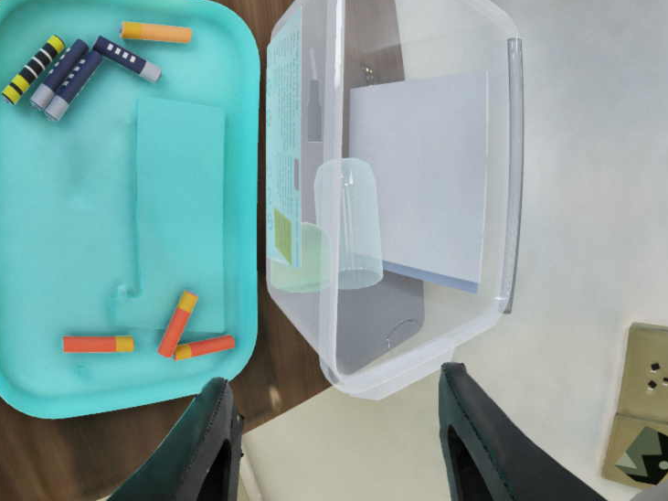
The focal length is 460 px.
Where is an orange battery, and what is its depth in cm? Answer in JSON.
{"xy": [135, 32], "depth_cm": 23.1}
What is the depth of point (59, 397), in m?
0.216
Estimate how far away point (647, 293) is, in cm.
27.7
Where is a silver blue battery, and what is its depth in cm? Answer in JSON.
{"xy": [114, 56], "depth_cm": 22.5}
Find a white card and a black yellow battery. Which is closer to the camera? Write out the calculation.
White card: at (431, 190), depth ≈ 31.1 cm
Black yellow battery: at (21, 85), depth ≈ 19.2 cm
Depths: 19.2 < 31.1
Closer: black yellow battery
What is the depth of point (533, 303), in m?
0.359
